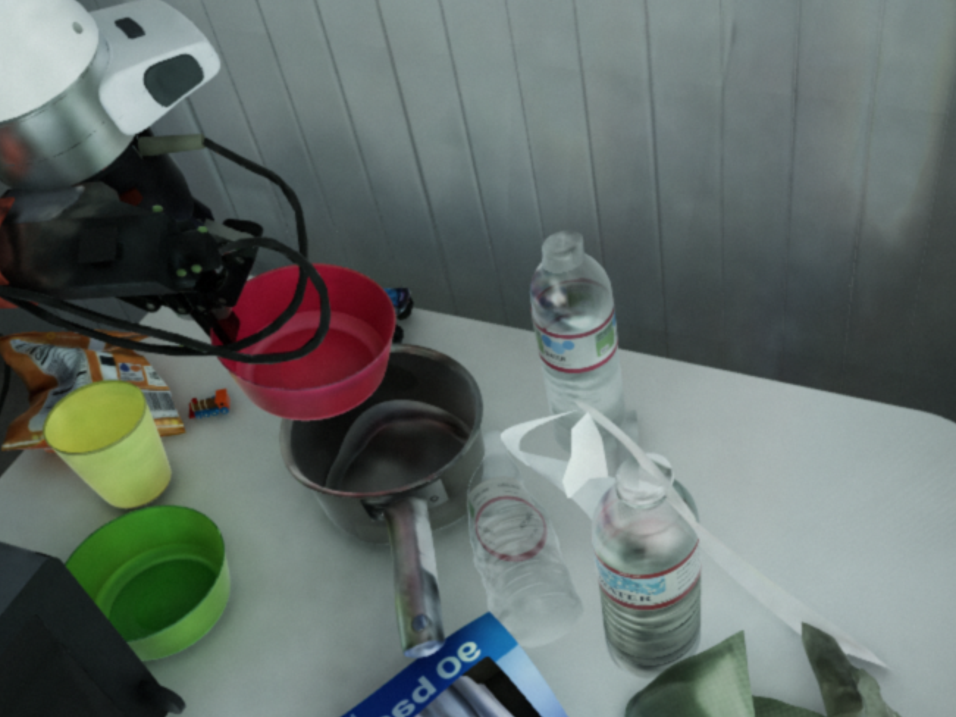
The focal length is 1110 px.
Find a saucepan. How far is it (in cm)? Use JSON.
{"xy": [391, 484], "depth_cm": 89.3}
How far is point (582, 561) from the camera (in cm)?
83.5
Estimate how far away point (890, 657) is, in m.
0.768
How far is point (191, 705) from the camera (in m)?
0.775
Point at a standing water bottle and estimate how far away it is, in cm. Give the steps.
Pixel: (649, 607)
Edges: (599, 585), (700, 572)
Size in pixels = sqrt((700 - 599)^2 + (585 - 572)^2) = 102 px
Actual size ≈ 6.4 cm
Depth = focal length * actual size / size in pixels = 1110 * 6.4 / 102 = 69.6 cm
